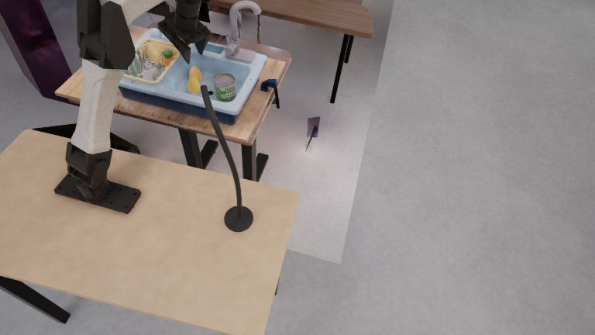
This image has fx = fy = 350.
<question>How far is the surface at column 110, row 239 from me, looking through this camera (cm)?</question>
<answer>82.8 cm</answer>
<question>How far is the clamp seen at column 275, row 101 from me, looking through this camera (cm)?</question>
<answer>114.4 cm</answer>
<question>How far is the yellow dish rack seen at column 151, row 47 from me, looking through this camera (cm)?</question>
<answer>107.3 cm</answer>
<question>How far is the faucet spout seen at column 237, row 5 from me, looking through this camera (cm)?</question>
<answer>95.9 cm</answer>
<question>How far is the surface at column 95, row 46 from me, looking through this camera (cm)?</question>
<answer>69.8 cm</answer>
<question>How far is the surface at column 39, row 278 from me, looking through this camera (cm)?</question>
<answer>76.1 cm</answer>
